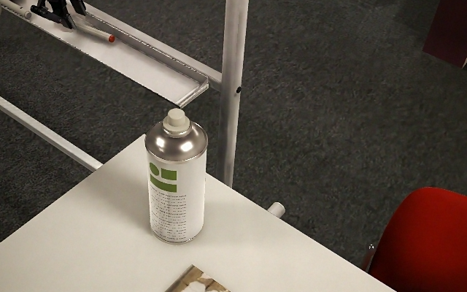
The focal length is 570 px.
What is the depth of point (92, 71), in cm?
205.8
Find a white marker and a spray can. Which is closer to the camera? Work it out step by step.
White marker: pixel (101, 34), depth ≈ 106.2 cm
Spray can: pixel (181, 216), depth ≈ 64.1 cm
Depths: 64.1 < 106.2
Answer: spray can
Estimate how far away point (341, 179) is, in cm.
176.4
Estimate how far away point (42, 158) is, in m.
1.747
